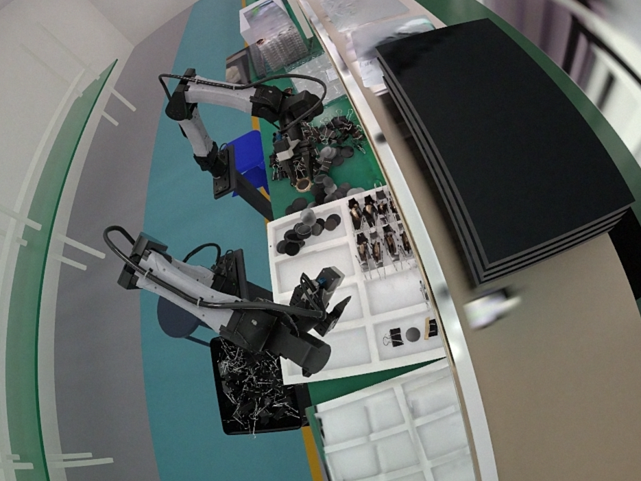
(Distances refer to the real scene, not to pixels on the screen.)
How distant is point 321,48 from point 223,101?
74.7 centimetres

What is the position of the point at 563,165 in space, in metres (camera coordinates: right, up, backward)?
(0.357, 0.113, -0.341)

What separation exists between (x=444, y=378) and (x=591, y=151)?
0.536 m

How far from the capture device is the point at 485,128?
0.404 metres

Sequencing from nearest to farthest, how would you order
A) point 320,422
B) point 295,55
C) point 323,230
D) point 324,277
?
point 324,277 → point 320,422 → point 323,230 → point 295,55

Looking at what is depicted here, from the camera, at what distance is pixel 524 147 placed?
372 mm

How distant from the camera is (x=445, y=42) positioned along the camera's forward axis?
491 millimetres

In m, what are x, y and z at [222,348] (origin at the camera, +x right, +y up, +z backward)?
(-0.322, -0.354, -0.926)

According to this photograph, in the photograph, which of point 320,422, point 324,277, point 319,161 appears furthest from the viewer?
point 319,161

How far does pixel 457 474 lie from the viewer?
49.3 cm

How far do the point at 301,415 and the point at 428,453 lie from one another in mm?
359

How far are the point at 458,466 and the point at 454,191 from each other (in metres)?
0.589

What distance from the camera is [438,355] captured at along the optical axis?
599mm

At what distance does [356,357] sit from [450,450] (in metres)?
0.318

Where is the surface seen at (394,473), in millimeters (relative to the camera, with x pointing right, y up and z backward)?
(167, -516, -531)

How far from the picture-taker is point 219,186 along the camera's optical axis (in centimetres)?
103.8

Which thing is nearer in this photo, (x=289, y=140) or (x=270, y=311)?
(x=270, y=311)

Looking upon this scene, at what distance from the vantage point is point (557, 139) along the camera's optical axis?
1.165 ft

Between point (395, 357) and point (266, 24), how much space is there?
1.474m

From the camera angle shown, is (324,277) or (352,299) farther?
(352,299)

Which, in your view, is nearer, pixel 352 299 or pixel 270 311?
pixel 270 311

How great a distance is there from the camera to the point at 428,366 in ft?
1.977

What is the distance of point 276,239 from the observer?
0.875 meters
